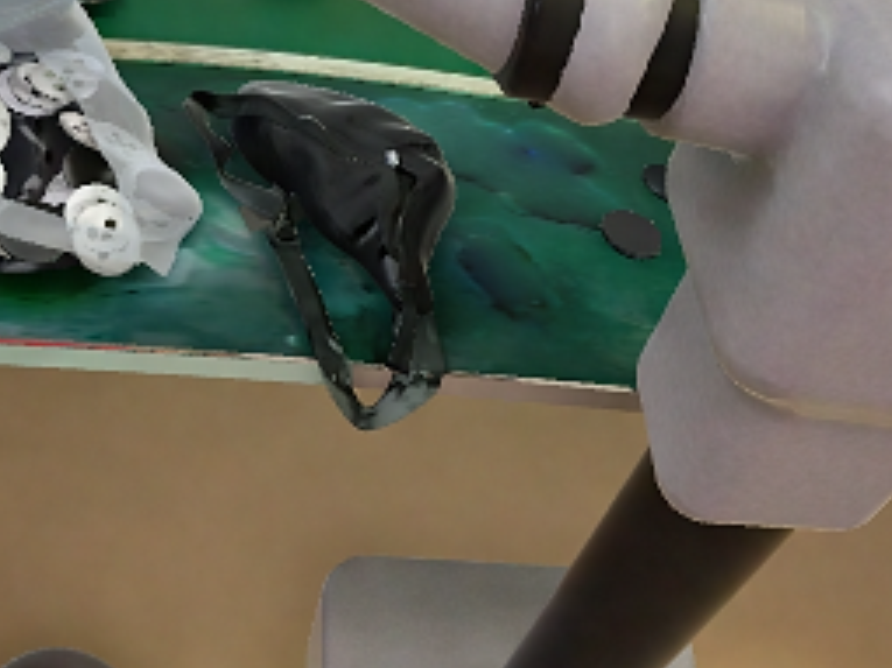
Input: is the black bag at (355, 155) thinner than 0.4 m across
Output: yes
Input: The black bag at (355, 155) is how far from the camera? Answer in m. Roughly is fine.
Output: 0.88
